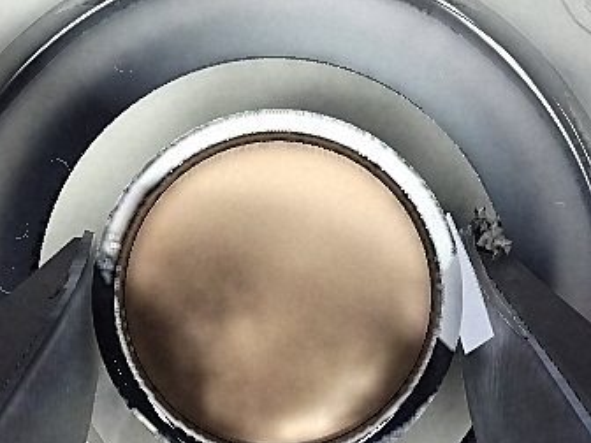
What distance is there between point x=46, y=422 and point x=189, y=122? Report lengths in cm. Roughly 5.4 cm in a straight line.
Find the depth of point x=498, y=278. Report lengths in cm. I'd estimate 10.5 cm.
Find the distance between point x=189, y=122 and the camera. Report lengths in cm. It's 13.3 cm away.
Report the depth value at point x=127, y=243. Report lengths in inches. Estimated at 4.2 in.
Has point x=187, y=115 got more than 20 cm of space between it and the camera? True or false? False
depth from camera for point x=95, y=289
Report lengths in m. 0.107 m or so.
